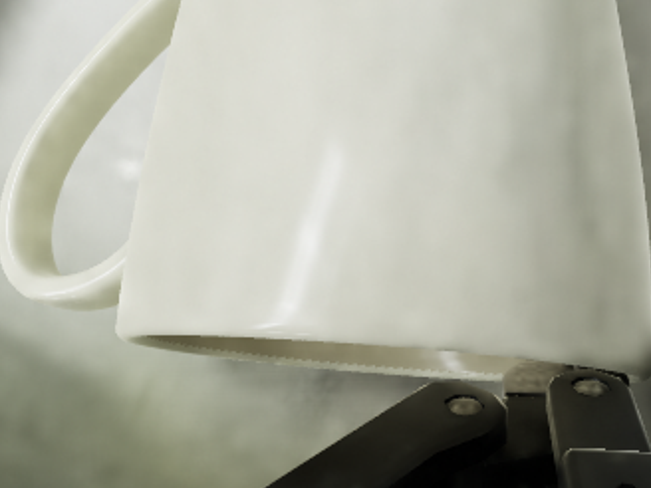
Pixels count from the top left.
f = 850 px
**The point at <243, 151> is how far from the camera? In centimetres, please. Number only.**
12

**Find which of the point at <40, 108> and the point at <469, 290> lies farther from the camera.**
point at <40, 108>

**Between the point at <40, 108> and the point at <278, 46>, what's the distance? In centimetres, please. Number only.**
13

**depth of the point at <251, 477>
In centimetres, please. Number only.**
21

**I need to know which is nearer the camera, the point at <56, 282> or the point at <278, 46>.**
point at <278, 46>

**Depth reading at the point at <290, 479>? In centimetres, please. Number only.**
10

**What's the spatial distance between the point at <469, 290> and the point at <56, 282>? In centimetres, please. Number only.**
9

